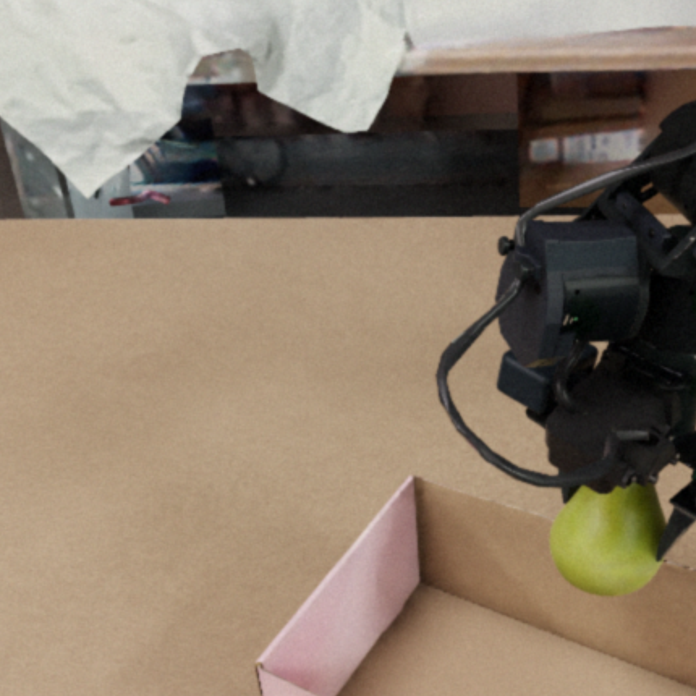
In camera coordinates, the spot at (59, 295) has a depth of 1.40 m.
In camera coordinates, the spot at (420, 342) has a depth of 1.27 m.
The distance from the camera to the spot at (123, 450) comes out to 1.17 m.
The camera sees the spot at (533, 248) at a depth of 0.64 m.
The spot at (88, 512) appears at a camera distance of 1.10 m.
The spot at (227, 669) lies at roughly 0.95 m from the camera.
